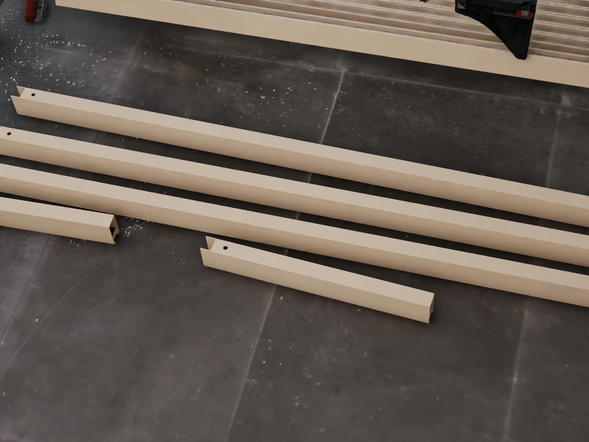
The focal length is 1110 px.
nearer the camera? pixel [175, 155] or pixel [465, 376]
pixel [465, 376]
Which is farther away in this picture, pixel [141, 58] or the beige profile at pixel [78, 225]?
pixel [141, 58]
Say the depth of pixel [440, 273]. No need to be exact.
1.3 metres
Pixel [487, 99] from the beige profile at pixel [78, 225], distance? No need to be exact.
0.6 metres
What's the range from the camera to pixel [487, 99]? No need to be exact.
1.5 metres
